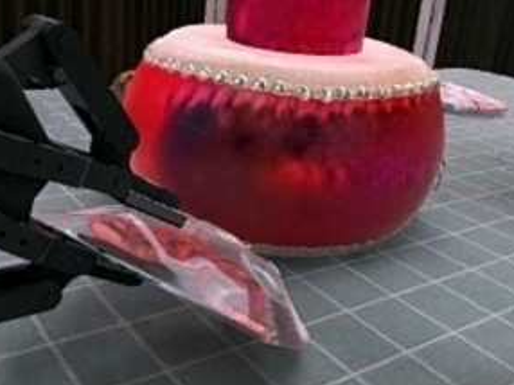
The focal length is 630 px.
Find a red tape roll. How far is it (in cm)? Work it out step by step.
Position in the image: (272, 27)
Endpoints: (226, 8), (366, 22)
Apparent size = sqrt((366 - 226)^2 + (22 - 8)^2) = 141 px
True size ≈ 9.8 cm
Depth = focal length * true size / apparent size = 630 * 9.8 / 141 = 43.8 cm
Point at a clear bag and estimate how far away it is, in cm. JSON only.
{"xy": [211, 270], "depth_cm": 28.2}
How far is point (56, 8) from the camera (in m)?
1.166
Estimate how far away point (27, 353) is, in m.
0.307
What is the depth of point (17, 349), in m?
0.309
